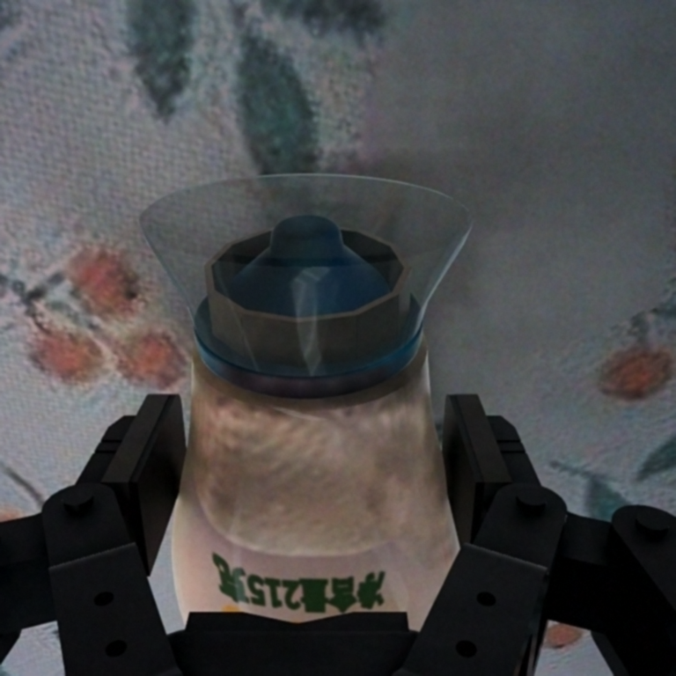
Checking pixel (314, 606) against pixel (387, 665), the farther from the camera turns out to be pixel (314, 606).
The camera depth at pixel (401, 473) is 13.9 cm.
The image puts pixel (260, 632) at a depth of 9.4 cm.
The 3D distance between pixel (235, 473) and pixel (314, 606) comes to 4.1 cm.
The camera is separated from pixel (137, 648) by 8.4 cm.
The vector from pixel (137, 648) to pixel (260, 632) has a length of 1.7 cm.
